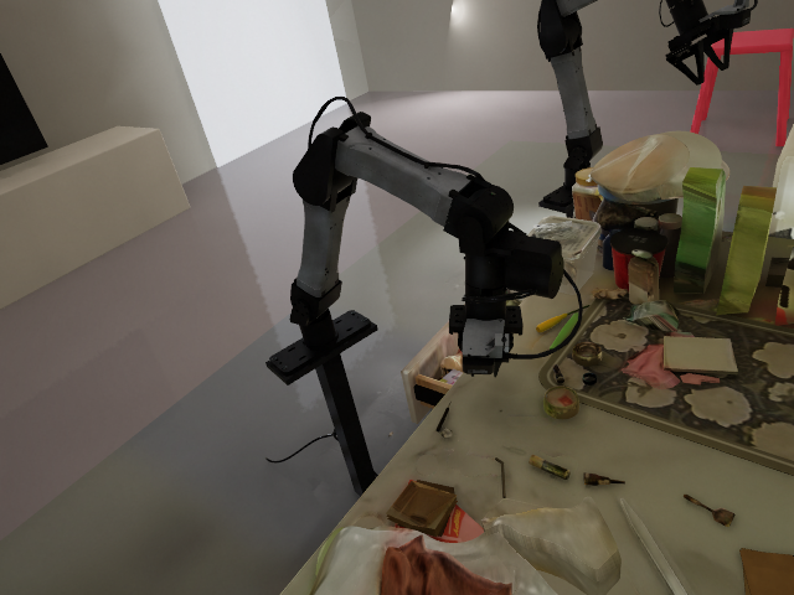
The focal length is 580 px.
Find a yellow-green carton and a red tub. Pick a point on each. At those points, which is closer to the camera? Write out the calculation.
Yellow-green carton: pixel (751, 229), depth ≈ 89.5 cm
Red tub: pixel (634, 242), depth ≈ 106.1 cm
Compare the depths: 89.5 < 106.1
Answer: yellow-green carton
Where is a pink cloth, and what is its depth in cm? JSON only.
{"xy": [644, 361], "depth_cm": 91.7}
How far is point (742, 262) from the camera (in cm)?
92.1
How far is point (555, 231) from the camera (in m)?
1.112
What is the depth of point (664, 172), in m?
1.019
